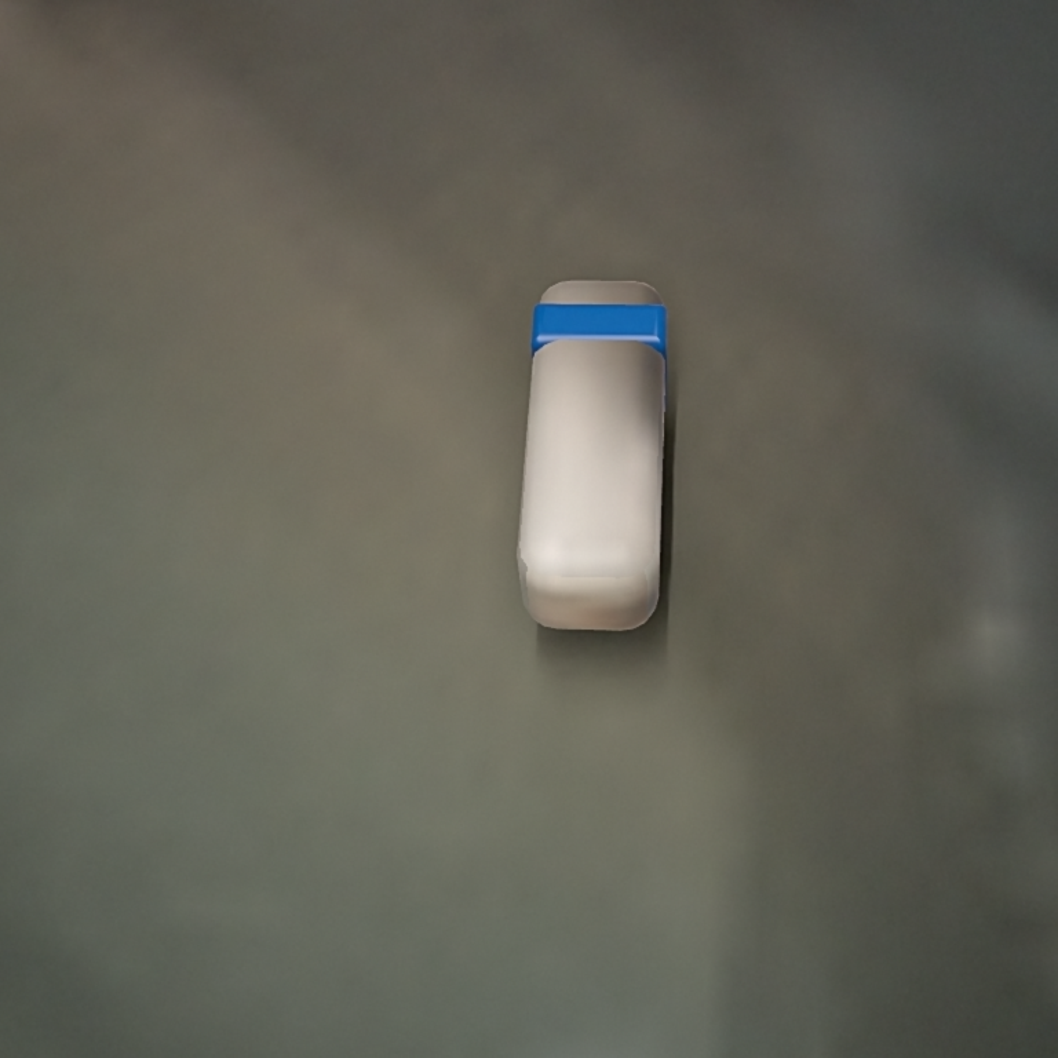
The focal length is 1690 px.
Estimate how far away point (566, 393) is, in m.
0.23
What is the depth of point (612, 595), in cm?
22.3
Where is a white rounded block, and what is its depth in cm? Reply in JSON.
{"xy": [579, 459], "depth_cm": 22.9}
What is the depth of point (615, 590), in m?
0.22
